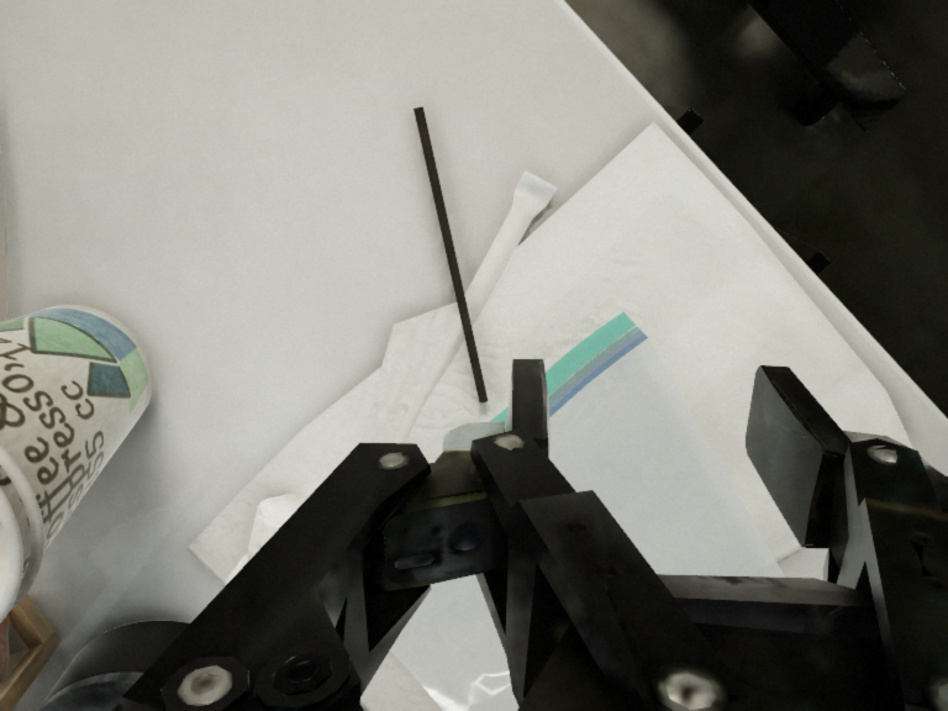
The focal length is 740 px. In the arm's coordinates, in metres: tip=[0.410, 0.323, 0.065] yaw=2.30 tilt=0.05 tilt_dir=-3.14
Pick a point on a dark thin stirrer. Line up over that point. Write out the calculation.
Dark thin stirrer: pixel (458, 284)
Where the gripper would land: (575, 267)
Offset right in the image ≈ -0.046 m
Offset up in the image ≈ -0.007 m
Image right, in the arm's axes = (cos(yaw), sin(yaw)) = (cos(2.30), sin(2.30)) = (-0.666, 0.746)
Image up, in the arm's axes = (-sin(yaw), cos(yaw)) = (-0.746, -0.666)
Move = offset right × image right + offset up × image up = -0.046 × (-0.666, 0.746) + (-0.007) × (-0.746, -0.666) = (0.036, -0.030) m
Goal = tip + move = (0.410, 0.323) + (0.036, -0.030) = (0.446, 0.293) m
Distance to move = √(0.036² + (-0.030)²) = 0.047 m
Lined up before moving (within 0.02 m)? 0.047 ≥ 0.02, so no
